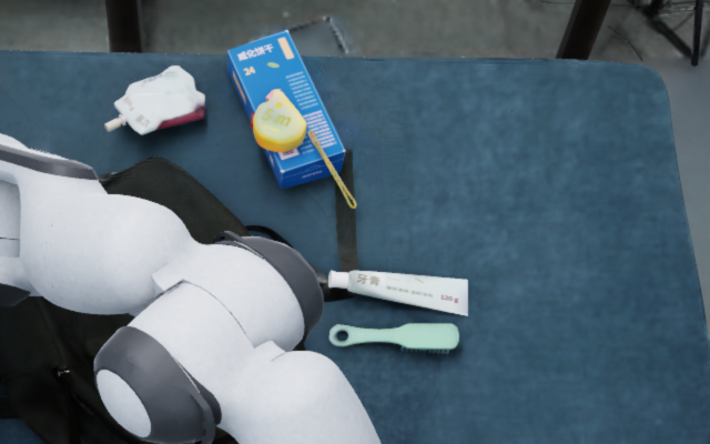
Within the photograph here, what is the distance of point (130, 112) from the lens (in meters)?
1.80

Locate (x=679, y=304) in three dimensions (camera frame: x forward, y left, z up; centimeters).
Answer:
(178.5, -43.5, -11.1)

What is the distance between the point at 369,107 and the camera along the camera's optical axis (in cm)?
189.3

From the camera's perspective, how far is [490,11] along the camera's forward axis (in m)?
2.94

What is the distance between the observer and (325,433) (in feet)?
3.52

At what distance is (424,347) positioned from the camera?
169.9 centimetres

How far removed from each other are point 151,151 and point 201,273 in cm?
71.6

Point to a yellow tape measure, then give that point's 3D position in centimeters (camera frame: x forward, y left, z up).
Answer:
(272,119), at (176.7, 11.0, 13.6)

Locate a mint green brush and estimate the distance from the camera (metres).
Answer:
[406, 337], 1.706 metres

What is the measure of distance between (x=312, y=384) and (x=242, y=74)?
0.84 meters

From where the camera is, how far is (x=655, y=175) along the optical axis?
188.0cm

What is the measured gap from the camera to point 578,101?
1930mm

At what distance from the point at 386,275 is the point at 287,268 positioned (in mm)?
599

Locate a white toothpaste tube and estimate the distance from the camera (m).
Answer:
[384, 282], 1.735 m

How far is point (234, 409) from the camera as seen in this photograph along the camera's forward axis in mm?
1089

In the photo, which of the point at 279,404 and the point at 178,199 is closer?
the point at 279,404

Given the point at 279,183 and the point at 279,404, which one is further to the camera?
the point at 279,183

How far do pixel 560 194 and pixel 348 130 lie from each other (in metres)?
0.31

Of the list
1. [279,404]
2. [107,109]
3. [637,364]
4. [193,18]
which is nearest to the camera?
[279,404]

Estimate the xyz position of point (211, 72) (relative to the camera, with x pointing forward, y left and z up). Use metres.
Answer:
(1.897, 0.205, 0.213)
